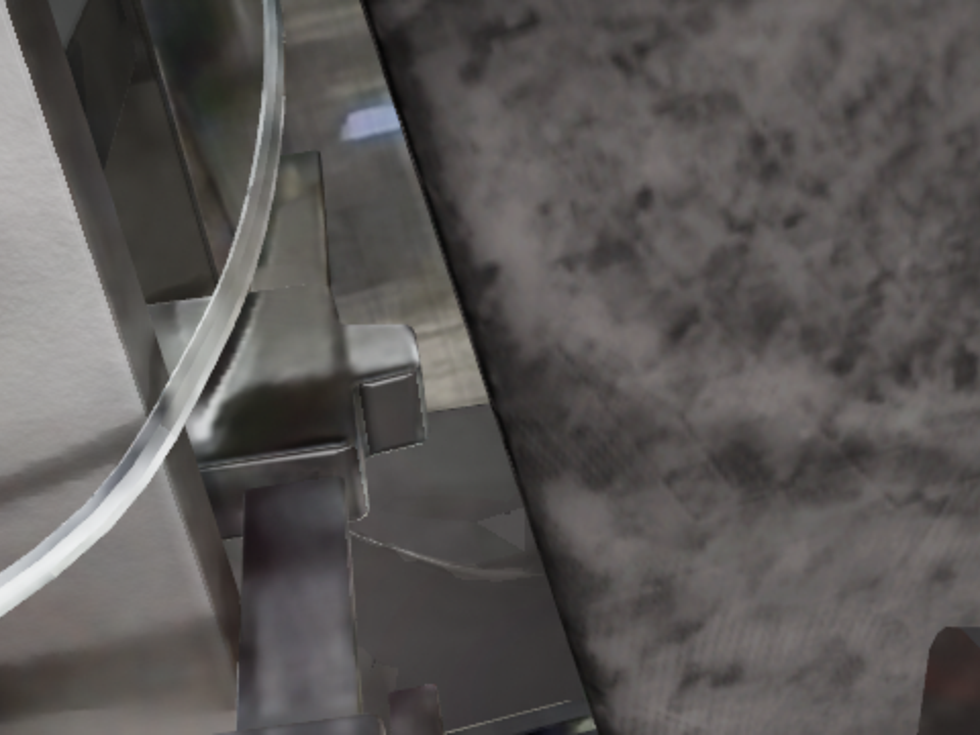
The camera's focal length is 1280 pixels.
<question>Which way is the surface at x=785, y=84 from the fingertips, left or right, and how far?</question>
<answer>right 7.0 cm</answer>
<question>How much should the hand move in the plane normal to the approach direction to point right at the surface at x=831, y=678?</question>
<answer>right 10.0 cm, then down 7.7 cm</answer>
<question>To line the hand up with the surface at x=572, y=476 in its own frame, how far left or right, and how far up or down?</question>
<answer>right 4.7 cm, then down 3.1 cm</answer>
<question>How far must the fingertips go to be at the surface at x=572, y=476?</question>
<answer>approx. 12.9 cm</answer>
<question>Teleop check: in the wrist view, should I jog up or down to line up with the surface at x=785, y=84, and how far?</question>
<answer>up 3.3 cm</answer>
